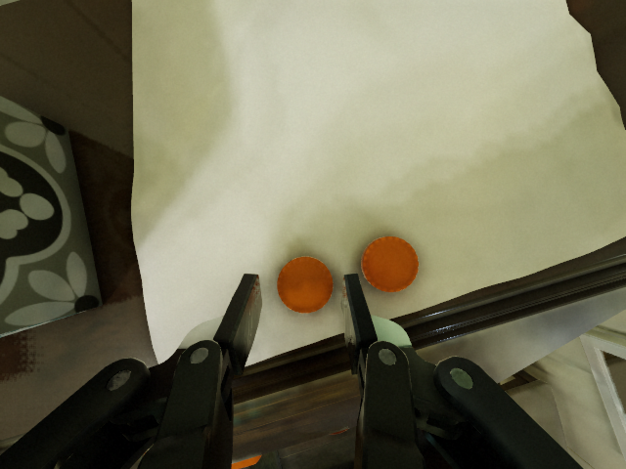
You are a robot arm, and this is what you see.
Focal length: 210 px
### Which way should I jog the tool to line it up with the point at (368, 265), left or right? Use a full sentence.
Relative to my fingers, the point at (368, 265) is on my right.

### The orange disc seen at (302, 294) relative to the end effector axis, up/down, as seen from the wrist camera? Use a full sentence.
According to the wrist camera, the orange disc seen at (302, 294) sits relative to the claw's center line at 0.5 inches down.

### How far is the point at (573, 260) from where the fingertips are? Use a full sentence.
The Euclidean distance from the gripper fingertips to the point at (573, 260) is 6.6 inches.

